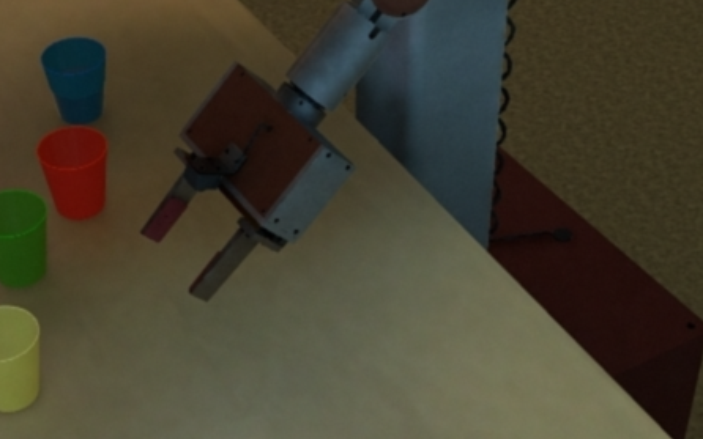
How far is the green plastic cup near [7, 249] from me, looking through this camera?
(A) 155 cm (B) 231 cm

(A)

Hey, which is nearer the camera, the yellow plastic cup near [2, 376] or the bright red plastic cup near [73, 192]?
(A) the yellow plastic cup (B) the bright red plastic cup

(A)

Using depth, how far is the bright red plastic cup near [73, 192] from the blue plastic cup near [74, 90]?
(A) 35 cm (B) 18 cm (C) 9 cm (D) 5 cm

(B)

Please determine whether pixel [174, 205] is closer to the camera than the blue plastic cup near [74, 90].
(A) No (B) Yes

(B)

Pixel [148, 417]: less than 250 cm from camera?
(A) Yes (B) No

(A)

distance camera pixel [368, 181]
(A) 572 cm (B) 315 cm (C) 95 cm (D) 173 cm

(D)

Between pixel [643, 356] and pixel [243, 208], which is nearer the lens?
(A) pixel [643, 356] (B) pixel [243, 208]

(B)

